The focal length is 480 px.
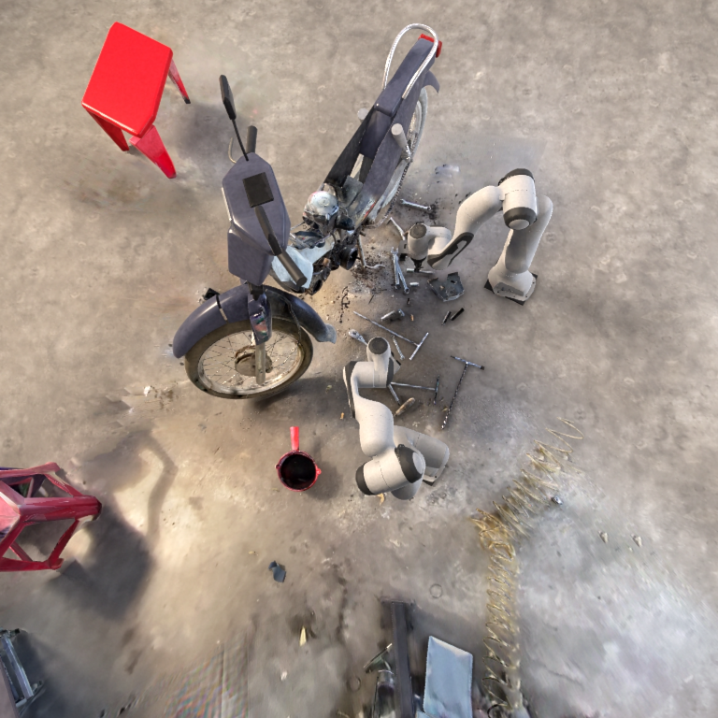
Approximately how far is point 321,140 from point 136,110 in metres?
0.911

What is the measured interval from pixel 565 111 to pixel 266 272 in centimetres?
200.5

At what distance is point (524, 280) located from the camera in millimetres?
2206

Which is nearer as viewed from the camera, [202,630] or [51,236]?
[202,630]

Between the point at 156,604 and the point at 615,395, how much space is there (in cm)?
218.7

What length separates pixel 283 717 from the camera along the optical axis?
1883mm

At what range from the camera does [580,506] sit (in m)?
2.019

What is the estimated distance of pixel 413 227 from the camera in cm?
195.1

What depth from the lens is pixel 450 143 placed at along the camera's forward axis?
8.299 feet

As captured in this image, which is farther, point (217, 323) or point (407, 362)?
point (407, 362)

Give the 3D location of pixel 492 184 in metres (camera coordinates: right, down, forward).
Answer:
(0.683, -0.894, 2.449)

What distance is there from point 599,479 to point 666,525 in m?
0.307

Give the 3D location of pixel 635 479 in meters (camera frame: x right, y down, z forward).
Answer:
(1.177, 0.512, 2.034)

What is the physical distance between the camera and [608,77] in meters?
2.577

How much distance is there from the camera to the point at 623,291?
2256mm

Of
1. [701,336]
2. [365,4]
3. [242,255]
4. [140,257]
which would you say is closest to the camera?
[242,255]

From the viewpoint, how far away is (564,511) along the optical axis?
2.017 m
